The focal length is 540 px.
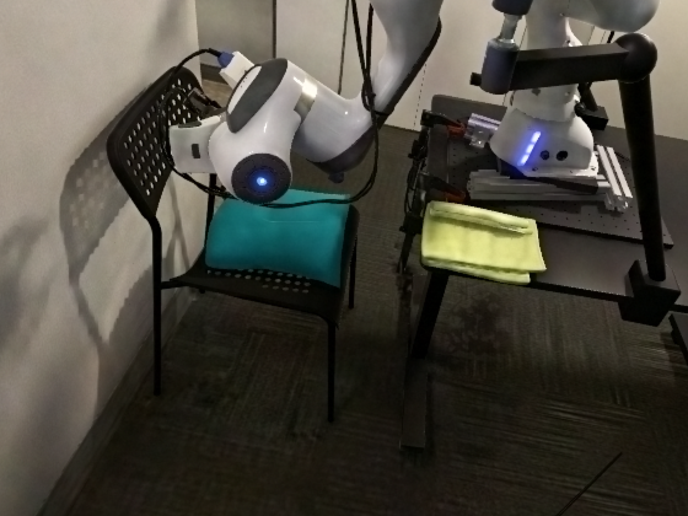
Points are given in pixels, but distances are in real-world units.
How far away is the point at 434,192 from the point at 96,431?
961 mm

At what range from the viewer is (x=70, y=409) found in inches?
48.68

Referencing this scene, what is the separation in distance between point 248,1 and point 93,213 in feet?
5.419

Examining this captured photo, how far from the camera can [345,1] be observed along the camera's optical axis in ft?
7.423

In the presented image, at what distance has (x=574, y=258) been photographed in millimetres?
946

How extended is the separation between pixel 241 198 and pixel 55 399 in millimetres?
743

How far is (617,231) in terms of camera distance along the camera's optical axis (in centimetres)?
98.9

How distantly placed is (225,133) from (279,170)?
0.343 feet

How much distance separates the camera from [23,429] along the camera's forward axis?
3.584 ft

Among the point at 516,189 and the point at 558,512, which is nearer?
the point at 516,189

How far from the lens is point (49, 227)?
3.314 ft

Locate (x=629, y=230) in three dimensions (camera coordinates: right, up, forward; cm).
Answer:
(56.1, 5.6, 99.5)

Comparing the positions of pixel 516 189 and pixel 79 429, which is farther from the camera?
pixel 79 429

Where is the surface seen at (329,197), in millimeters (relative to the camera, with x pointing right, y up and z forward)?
(-27, 155, 1349)

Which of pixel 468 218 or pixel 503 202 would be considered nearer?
pixel 468 218

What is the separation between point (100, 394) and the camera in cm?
134.9

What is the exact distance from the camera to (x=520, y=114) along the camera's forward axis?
0.975 m
